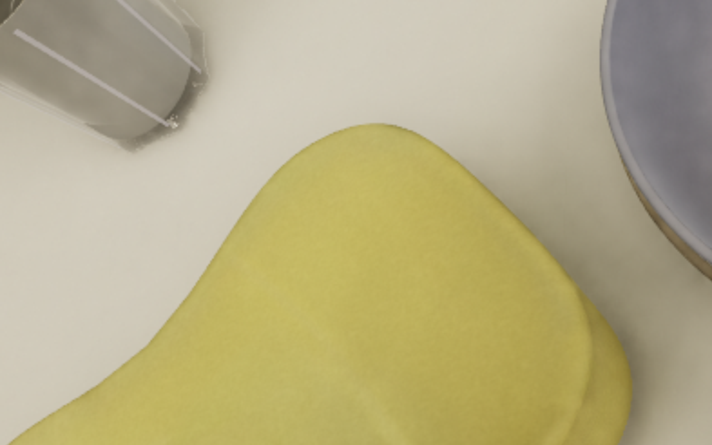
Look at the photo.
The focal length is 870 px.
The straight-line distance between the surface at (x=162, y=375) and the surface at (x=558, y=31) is 19 centimeters.
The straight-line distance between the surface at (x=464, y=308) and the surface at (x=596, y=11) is 14 centimeters.
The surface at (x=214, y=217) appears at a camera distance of 36 centimeters.
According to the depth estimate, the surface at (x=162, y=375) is 27 centimeters from the camera.
